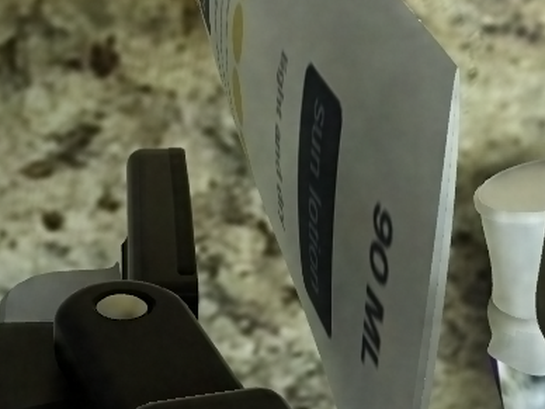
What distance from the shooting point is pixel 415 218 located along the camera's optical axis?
0.450 ft

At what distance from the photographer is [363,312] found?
6.04 inches

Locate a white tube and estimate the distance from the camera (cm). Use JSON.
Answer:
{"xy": [351, 128], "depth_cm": 15.2}

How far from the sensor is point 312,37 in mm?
166

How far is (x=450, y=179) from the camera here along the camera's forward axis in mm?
128

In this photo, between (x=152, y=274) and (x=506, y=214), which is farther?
(x=506, y=214)

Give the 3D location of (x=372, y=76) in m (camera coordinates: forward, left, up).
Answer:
(0.146, -0.010, 0.013)

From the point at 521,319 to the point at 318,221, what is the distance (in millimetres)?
138

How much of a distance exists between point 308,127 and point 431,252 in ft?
0.130

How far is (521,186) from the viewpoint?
0.978ft

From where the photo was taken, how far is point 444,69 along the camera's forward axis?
12.7 cm

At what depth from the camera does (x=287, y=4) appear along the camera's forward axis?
0.582ft

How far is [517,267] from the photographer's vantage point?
0.955ft

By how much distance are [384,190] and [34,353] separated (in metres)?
0.039

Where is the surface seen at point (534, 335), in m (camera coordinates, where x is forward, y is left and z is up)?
(0.292, -0.052, -0.026)

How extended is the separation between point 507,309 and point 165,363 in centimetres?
19.0
